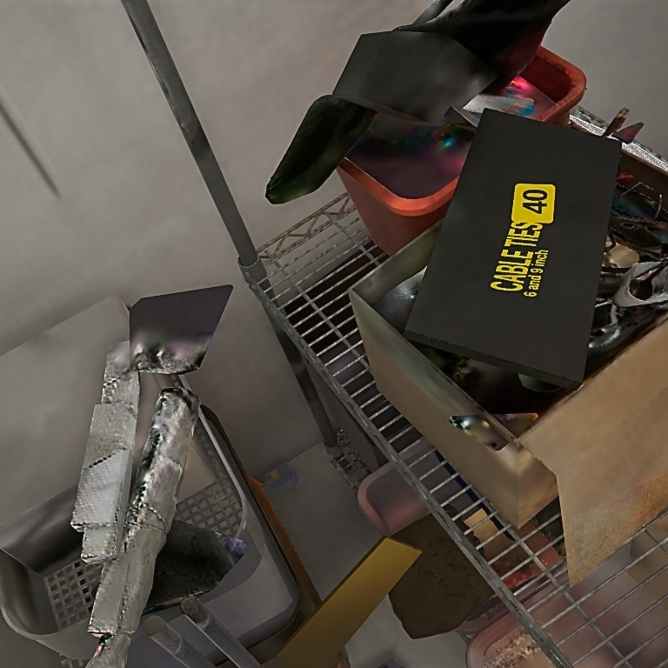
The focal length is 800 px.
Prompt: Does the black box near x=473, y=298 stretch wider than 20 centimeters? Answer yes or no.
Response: no

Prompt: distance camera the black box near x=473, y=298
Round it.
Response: approx. 71 centimeters

